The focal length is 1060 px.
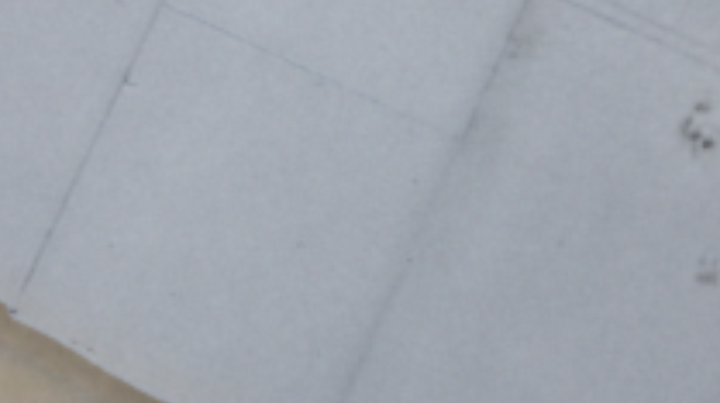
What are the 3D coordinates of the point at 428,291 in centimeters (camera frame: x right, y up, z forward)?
(2.6, -3.2, 38.8)

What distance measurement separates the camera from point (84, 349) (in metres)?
0.412

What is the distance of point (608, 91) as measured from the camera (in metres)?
0.377

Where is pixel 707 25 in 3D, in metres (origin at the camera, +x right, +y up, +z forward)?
(0.126, 0.064, 0.370)

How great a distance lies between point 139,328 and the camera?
0.408m

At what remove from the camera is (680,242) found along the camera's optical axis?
1.219ft

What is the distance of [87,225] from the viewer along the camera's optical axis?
1.352 feet

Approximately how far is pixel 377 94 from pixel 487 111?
4.1 centimetres

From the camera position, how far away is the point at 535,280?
0.381m

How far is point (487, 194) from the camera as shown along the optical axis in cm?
38.5

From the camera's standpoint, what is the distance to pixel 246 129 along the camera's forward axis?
1.317 ft

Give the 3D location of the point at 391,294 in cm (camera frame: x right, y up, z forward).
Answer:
(1.2, -3.4, 39.1)

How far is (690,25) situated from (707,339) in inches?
4.46

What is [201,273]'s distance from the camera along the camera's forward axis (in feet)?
1.325
